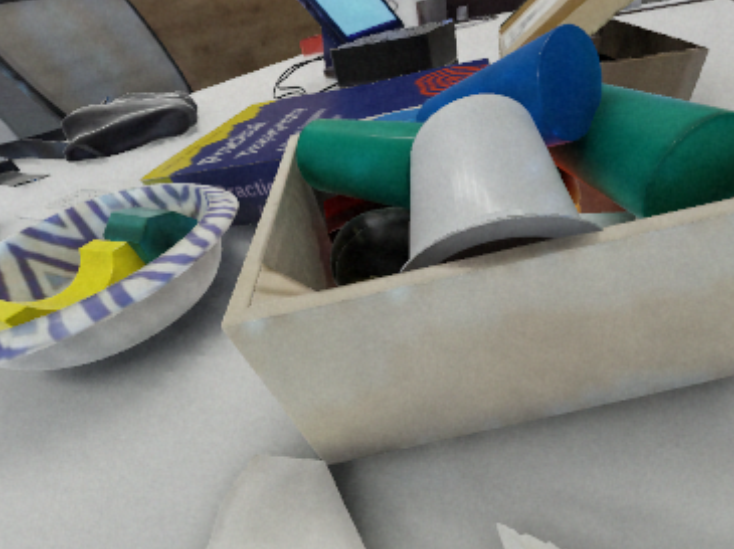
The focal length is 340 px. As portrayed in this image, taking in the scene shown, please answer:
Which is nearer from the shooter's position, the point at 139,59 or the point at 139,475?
the point at 139,475

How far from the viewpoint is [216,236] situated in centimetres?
16.7

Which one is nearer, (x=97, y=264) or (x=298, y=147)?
(x=298, y=147)

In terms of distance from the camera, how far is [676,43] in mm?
249

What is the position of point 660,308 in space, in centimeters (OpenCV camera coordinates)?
(6.8, 0.8, 7.1)

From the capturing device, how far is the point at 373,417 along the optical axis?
0.089m

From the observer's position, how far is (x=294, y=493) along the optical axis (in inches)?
3.63

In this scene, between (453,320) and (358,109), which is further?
(358,109)

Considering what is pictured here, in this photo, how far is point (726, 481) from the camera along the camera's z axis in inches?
2.80

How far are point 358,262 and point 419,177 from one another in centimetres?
3.6

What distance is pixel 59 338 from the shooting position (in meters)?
0.130

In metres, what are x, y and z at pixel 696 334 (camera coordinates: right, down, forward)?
(0.085, 0.016, 0.077)

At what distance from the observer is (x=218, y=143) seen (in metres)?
0.284

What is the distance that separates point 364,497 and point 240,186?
0.678 ft

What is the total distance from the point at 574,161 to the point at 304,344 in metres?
0.101

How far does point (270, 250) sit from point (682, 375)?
0.400 ft

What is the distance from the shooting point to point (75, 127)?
625mm
